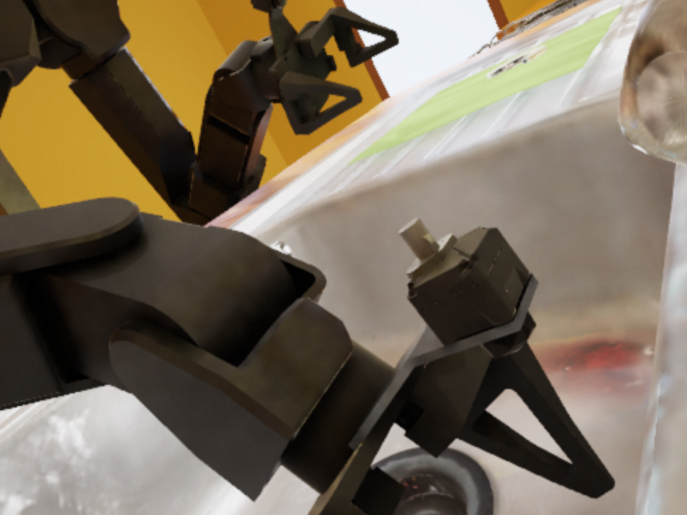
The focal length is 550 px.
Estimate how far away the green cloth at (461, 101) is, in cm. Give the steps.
Real size ≈ 25.0 cm
Endpoints: (373, 143), (604, 35)
Size in the image = √((604 - 373)² + (143 - 35)²) = 255 px
Depth = focal length · real size / size in the image = 550 · 25.0 / 255 = 53.9 cm
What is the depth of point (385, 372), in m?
0.211
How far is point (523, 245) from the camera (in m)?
0.406
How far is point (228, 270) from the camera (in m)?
0.220
